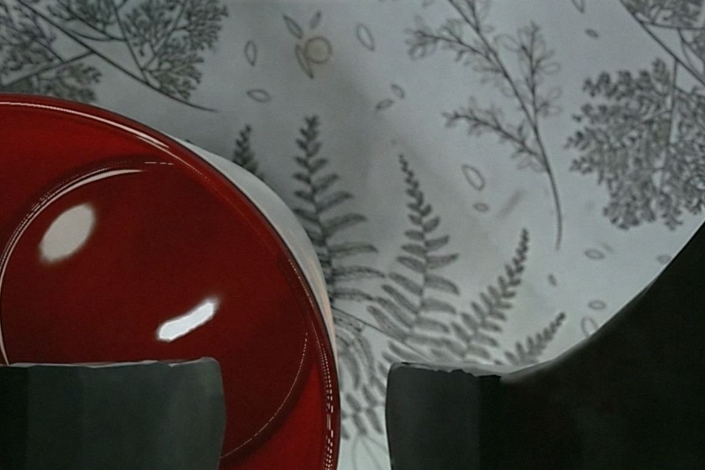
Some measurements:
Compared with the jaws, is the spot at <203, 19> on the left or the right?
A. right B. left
B.
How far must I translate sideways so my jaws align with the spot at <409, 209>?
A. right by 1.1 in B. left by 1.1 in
A.
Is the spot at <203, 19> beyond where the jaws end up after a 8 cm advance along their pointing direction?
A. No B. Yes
B.
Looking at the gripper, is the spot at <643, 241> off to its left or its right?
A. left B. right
B.
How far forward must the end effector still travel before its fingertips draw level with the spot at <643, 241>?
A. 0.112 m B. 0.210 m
A.
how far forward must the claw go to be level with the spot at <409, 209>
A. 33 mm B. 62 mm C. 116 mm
C.
